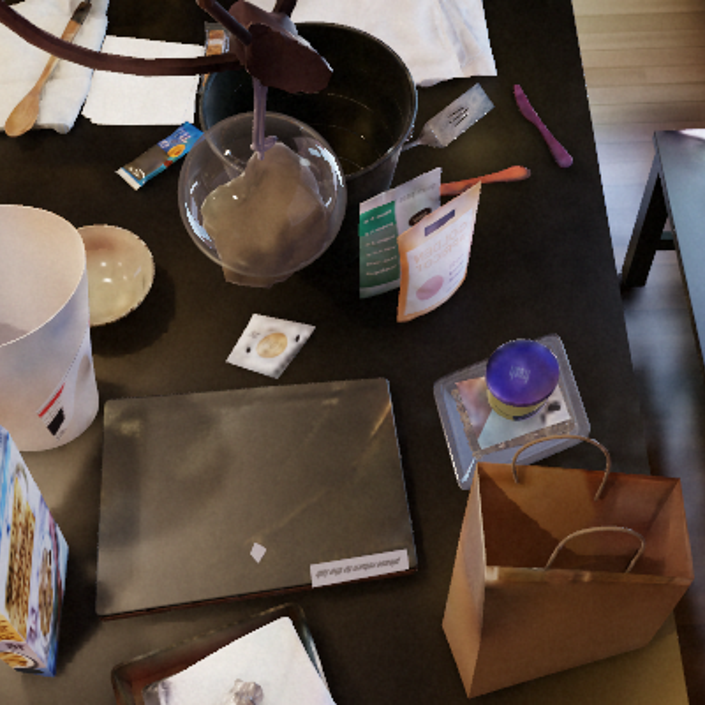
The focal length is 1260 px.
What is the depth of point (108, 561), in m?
1.557
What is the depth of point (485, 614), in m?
1.371
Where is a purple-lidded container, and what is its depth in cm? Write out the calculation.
Position in the image: (531, 381)
Opposite edges: (485, 373), (558, 373)
Apparent span = 558 - 485 = 73 px
Actual span ≈ 9.2 cm
Depth = focal length * actual span / apparent span = 1260 * 9.2 / 73 = 158.8 cm
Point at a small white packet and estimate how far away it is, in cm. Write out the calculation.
Position in the image: (263, 355)
Opposite edges: (246, 329), (293, 357)
Apparent span = sqrt((293 - 246)^2 + (357 - 329)^2) = 55 px
Actual span ≈ 8.0 cm
Depth = focal length * actual span / apparent span = 1260 * 8.0 / 55 = 183.3 cm
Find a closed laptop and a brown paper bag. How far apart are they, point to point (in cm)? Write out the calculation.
Closed laptop: at (293, 513), depth ≈ 158.8 cm
Brown paper bag: at (531, 550), depth ≈ 147.5 cm
Gap in the image plane ≈ 28.7 cm
Depth gap = 158.8 - 147.5 = 11.3 cm
Total distance = sqrt(gap in the image plane^2 + depth gap^2) = sqrt(28.7^2 + 11.3^2) = 30.8 cm
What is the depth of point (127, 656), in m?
1.522
